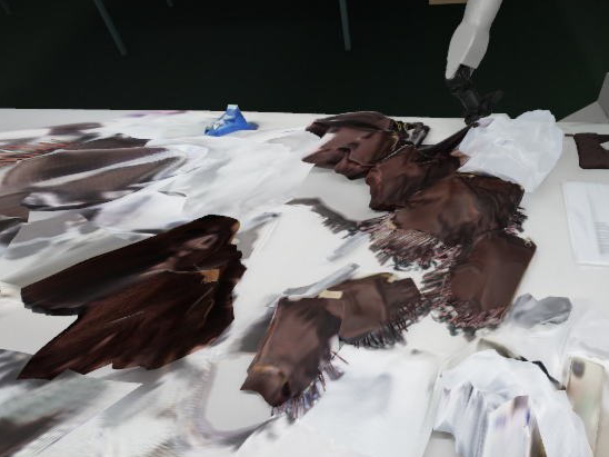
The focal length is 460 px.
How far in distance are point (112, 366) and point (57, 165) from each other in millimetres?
934

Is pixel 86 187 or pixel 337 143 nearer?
pixel 337 143

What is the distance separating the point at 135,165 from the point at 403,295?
1.12 meters

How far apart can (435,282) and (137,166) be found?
1167 mm

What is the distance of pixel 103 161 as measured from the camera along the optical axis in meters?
1.78

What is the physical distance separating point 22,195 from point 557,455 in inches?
70.23

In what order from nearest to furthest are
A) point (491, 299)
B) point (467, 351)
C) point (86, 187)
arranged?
point (467, 351), point (491, 299), point (86, 187)

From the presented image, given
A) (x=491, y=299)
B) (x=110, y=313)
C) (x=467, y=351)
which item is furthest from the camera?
(x=110, y=313)

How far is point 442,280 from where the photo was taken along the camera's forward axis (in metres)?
1.27

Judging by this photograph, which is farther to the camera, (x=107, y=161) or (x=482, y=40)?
(x=107, y=161)

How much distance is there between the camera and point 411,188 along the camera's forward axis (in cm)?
144.9

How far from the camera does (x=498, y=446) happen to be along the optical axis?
2.585ft

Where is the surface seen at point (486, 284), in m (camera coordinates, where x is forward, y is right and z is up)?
(1.225, 0.502, -0.153)

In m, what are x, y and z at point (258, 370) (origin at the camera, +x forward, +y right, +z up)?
(1.142, -0.112, -0.353)

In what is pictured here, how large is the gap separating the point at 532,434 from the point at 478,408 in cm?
12.2

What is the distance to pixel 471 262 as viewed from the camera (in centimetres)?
126.5

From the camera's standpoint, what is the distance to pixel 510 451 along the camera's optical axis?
0.78 meters

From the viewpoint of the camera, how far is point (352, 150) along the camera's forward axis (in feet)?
4.91

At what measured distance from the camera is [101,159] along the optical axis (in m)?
1.79

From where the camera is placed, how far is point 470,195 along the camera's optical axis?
1362 mm

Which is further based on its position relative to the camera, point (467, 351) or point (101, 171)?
point (101, 171)

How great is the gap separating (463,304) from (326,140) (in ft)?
2.32

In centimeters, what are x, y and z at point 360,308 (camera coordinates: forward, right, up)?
(125.1, 15.7, -22.1)
